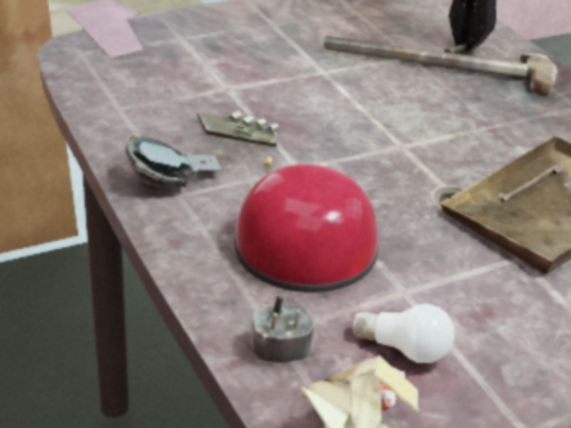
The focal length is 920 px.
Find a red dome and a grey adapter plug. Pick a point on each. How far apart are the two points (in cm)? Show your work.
Red dome: at (292, 249), depth ≈ 93.5 cm
Grey adapter plug: at (280, 342), depth ≈ 85.6 cm
Gap in the image plane ≈ 9.1 cm
Depth gap = 93.5 − 85.6 = 7.9 cm
Straight-line distance = √(gap in the image plane² + depth gap²) = √(9.1² + 7.9²) = 12.1 cm
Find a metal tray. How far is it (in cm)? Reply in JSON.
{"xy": [547, 209], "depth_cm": 111.7}
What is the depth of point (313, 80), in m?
1.316
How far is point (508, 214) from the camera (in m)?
1.100
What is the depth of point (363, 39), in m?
1.435
